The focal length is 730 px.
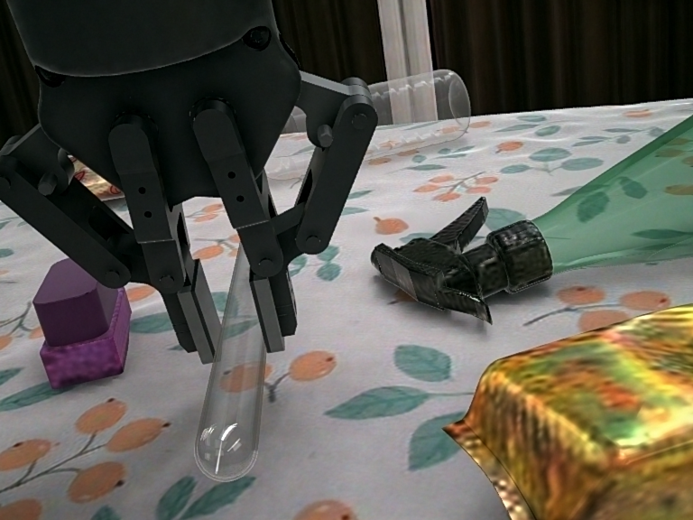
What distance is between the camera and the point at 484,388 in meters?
0.20

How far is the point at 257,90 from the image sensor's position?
0.23m

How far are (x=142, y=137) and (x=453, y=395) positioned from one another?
0.15m

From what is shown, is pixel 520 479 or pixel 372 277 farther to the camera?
pixel 372 277

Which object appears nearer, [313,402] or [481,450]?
[481,450]

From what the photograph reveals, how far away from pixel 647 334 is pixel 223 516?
14.1 cm

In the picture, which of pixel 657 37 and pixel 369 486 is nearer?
pixel 369 486

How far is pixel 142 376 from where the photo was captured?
0.33 meters

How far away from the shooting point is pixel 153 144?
0.23m

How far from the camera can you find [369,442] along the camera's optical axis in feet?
0.85

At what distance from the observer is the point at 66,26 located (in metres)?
0.19

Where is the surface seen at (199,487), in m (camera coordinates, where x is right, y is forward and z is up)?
(-0.050, 0.251, -0.078)

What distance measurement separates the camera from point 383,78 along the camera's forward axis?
92.7 centimetres

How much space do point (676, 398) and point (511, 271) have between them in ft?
0.53

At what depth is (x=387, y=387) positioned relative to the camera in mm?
288

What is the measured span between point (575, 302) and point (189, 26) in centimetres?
21.4

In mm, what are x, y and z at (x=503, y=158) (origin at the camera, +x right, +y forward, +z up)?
(123, 573, 79)

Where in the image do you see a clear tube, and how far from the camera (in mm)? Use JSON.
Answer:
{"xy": [235, 367], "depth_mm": 254}

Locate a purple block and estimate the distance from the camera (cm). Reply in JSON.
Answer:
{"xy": [87, 328], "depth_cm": 32.7}
